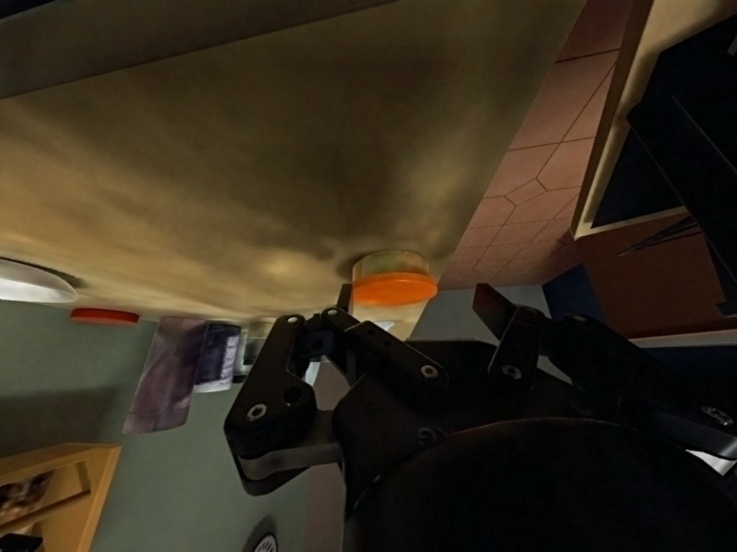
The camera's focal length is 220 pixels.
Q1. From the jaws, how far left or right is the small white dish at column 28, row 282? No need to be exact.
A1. 30 cm left

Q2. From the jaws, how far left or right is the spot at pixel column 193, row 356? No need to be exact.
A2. 35 cm left

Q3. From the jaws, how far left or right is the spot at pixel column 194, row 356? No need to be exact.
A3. 35 cm left

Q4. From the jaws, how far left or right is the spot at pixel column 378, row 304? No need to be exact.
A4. 2 cm left

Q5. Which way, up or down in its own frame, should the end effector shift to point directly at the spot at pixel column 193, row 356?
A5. down

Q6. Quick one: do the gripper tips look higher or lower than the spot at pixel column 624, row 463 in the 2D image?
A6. higher

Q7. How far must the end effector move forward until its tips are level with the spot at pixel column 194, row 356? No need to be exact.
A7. about 16 cm

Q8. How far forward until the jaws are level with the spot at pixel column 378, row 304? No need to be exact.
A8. about 4 cm

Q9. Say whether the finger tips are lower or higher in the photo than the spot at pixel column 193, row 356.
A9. higher

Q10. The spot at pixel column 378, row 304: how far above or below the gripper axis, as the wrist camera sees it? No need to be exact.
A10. 4 cm down

